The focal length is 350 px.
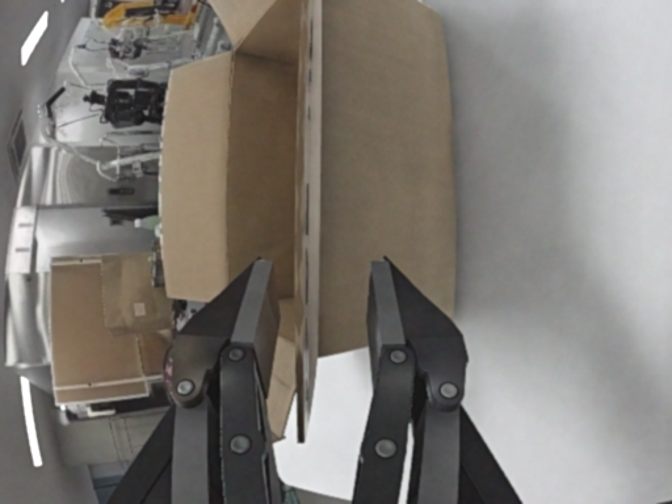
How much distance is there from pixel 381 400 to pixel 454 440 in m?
0.019

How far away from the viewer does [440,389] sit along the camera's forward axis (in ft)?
0.239

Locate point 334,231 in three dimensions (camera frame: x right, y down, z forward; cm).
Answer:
(-0.1, -0.9, 15.8)

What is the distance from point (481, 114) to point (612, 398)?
0.176m

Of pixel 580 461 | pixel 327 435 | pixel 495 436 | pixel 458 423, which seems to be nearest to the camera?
pixel 458 423

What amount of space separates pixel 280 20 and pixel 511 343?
0.267 meters

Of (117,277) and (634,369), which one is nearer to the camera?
(634,369)

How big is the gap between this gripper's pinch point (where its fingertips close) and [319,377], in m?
0.261

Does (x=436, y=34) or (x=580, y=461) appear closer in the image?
(x=580, y=461)

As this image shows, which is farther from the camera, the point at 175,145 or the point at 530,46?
the point at 175,145

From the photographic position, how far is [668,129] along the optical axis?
100 millimetres

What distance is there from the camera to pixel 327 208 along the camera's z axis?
0.509 feet

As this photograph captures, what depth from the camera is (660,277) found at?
0.361 feet

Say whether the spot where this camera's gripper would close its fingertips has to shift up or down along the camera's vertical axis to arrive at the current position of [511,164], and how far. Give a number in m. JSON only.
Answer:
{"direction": "up", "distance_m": 0.063}

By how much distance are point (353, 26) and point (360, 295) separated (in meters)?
0.140

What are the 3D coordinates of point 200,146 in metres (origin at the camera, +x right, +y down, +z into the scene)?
(-0.113, -0.088, 0.267)

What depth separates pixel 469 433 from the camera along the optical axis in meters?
0.068

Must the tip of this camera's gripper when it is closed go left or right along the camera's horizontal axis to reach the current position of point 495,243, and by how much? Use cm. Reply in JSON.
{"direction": "right", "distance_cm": 9.7}

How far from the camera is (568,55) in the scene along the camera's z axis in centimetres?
13.6

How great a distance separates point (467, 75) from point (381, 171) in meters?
0.096

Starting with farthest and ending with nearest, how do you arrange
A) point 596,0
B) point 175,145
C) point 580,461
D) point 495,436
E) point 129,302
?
1. point 129,302
2. point 175,145
3. point 495,436
4. point 580,461
5. point 596,0

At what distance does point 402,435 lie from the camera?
6.5cm

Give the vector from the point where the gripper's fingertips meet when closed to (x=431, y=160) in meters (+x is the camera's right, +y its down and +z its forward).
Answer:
(0.060, -0.067, 0.071)

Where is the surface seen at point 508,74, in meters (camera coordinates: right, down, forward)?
(0.101, -0.104, 0.169)

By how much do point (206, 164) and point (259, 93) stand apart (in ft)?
0.247

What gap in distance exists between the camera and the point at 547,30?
0.142 meters

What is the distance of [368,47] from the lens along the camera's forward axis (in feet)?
0.537
